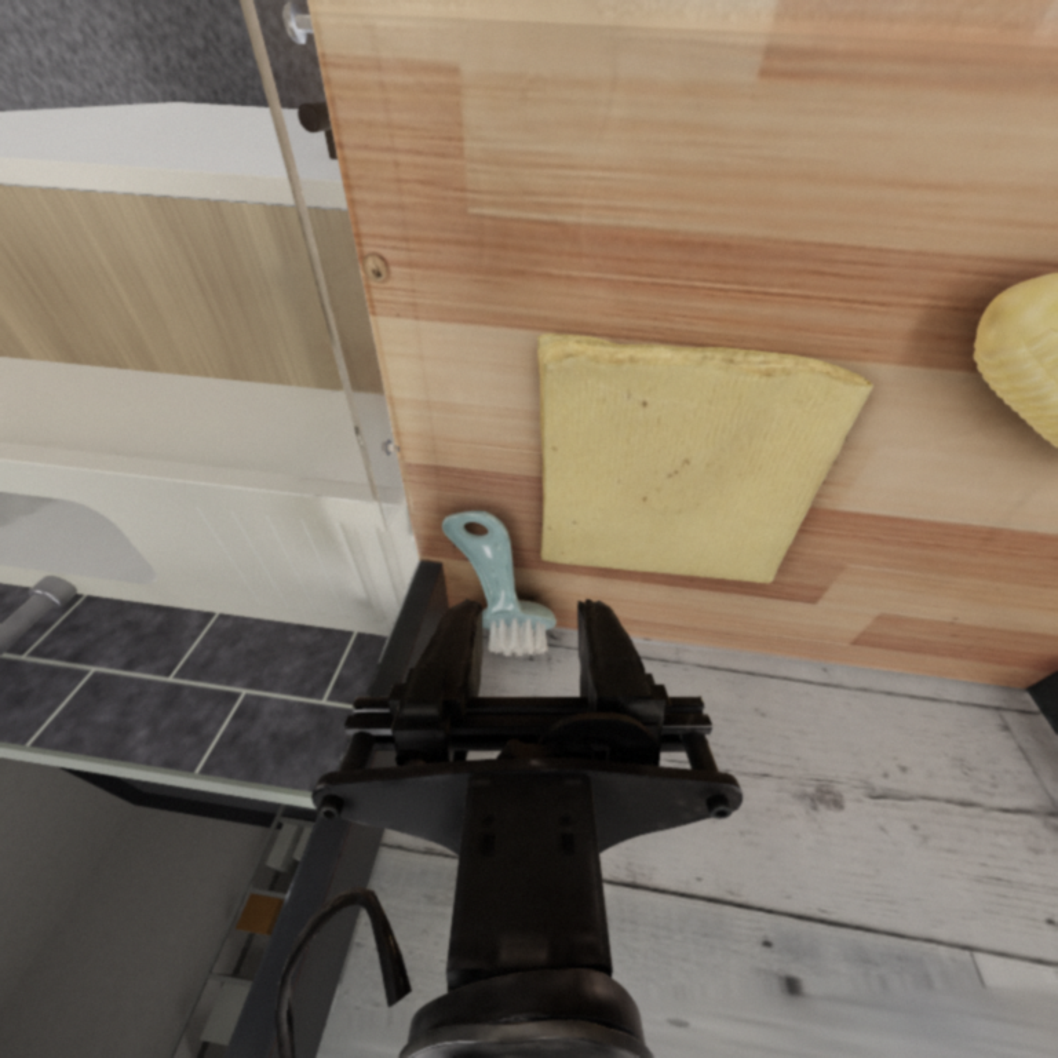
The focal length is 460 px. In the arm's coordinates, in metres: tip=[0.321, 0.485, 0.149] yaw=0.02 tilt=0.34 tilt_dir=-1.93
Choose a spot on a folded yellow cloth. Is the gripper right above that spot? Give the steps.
Folded yellow cloth: at (711, 436)
Where the gripper would land: (544, 528)
Gap right in the image: about 0.059 m
Gap up in the image: about 0.053 m
Image right, in the arm's axes = (cos(yaw), sin(yaw)) = (cos(0.02), sin(0.02)) = (1.000, 0.020)
Image up, in the arm's axes = (-sin(yaw), cos(yaw)) = (-0.020, 1.000)
Move = gap right * image right + gap up * image up = 0.059 * (1.000, 0.020) + 0.053 * (-0.020, 1.000) = (0.058, 0.054) m
Target = tip + move = (0.321, 0.485) + (0.058, 0.054) = (0.379, 0.539) m
Length of the move = sqrt(0.058^2 + 0.054^2) = 0.079 m
Lined up (within 0.02 m)? 0.079 >= 0.02, so no
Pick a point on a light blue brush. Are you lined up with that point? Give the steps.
Light blue brush: at (498, 579)
Where the gripper would land: (544, 528)
Gap right in the image: about -0.023 m
Gap up in the image: about -0.040 m
Image right, in the arm's axes = (cos(yaw), sin(yaw)) = (cos(0.02), sin(0.02)) = (1.000, 0.020)
Image up, in the arm's axes = (-sin(yaw), cos(yaw)) = (-0.020, 1.000)
Move = gap right * image right + gap up * image up = -0.023 * (1.000, 0.020) + (-0.040) * (-0.020, 1.000) = (-0.022, -0.040) m
Target = tip + move = (0.321, 0.485) + (-0.022, -0.040) = (0.299, 0.445) m
Length of the move = sqrt((-0.022)^2 + (-0.040)^2) = 0.046 m
Lined up (within 0.02 m)? 0.046 >= 0.02, so no
